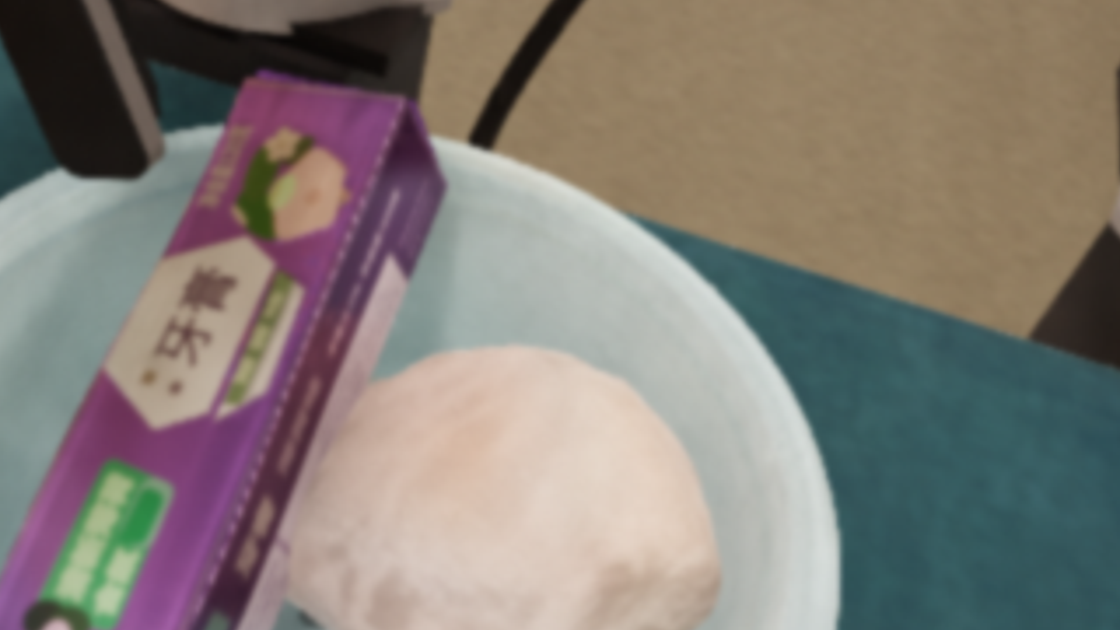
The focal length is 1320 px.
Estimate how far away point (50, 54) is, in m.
0.225
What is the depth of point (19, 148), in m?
0.533
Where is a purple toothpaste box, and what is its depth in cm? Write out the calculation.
Location: (243, 362)
Endpoints: (87, 394), (307, 490)
Size in the image = sqrt((307 - 87)^2 + (490 - 394)^2) = 240 px
Physical size: about 6.3 cm
Depth = focal length * physical size / size in the image = 1320 * 6.3 / 240 = 34.6 cm
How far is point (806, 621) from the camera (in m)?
0.322
